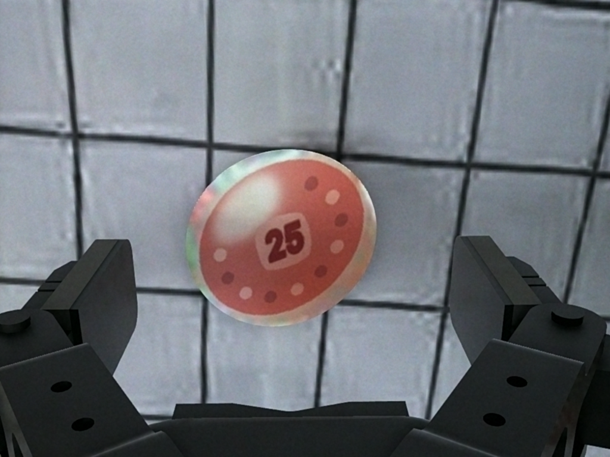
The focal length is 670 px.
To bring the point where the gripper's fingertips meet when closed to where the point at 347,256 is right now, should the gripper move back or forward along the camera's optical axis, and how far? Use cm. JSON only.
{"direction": "forward", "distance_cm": 2.0}

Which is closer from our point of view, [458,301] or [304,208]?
[458,301]

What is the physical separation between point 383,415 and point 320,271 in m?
0.089

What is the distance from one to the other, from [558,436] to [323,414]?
0.095 ft

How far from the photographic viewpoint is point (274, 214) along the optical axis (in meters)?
0.170

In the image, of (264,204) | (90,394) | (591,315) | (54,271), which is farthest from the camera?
(264,204)

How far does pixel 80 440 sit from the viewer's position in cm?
7.3

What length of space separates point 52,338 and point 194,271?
7.3cm

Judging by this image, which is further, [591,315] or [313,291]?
[313,291]

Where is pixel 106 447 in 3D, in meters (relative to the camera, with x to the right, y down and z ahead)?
(-0.021, 0.023, 0.071)

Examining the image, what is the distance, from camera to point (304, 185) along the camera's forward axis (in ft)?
0.551

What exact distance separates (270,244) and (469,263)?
0.181 feet

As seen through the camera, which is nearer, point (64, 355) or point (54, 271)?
point (64, 355)

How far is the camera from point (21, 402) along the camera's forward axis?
0.260 feet

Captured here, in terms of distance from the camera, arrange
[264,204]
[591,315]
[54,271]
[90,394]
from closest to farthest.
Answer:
1. [90,394]
2. [591,315]
3. [54,271]
4. [264,204]

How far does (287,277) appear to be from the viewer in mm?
176

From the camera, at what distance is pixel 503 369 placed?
85 millimetres

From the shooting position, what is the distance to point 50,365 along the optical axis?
0.087 m

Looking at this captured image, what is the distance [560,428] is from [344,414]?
27mm

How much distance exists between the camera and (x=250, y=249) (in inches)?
6.82

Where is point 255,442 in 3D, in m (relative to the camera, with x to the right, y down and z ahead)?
(-0.006, 0.026, 0.081)

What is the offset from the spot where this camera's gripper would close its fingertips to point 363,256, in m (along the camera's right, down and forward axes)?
(0.018, -0.003, 0.020)

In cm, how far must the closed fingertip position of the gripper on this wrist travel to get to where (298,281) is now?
2.2

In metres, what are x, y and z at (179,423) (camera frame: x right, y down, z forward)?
(-0.016, 0.025, 0.085)

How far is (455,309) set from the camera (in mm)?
151

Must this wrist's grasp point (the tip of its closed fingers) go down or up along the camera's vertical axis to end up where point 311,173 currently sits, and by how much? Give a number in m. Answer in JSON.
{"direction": "up", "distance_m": 0.024}

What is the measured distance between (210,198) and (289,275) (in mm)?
29
